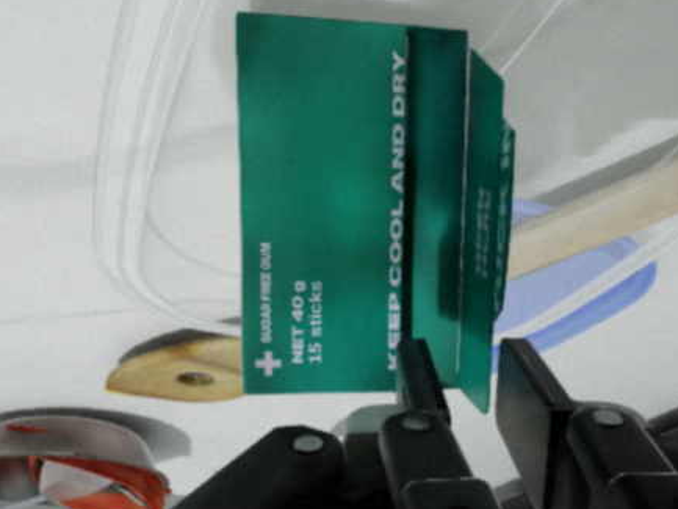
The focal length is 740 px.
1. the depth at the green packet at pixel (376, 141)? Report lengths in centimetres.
17.7 cm.
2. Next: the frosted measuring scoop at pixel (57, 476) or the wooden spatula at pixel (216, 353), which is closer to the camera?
The wooden spatula.
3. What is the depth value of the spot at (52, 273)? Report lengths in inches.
11.7 in.
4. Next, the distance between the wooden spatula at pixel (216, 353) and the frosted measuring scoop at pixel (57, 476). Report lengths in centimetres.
19.4 cm.
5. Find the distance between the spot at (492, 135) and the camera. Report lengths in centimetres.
16.5 cm.
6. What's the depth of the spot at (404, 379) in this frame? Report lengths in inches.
5.8 in.
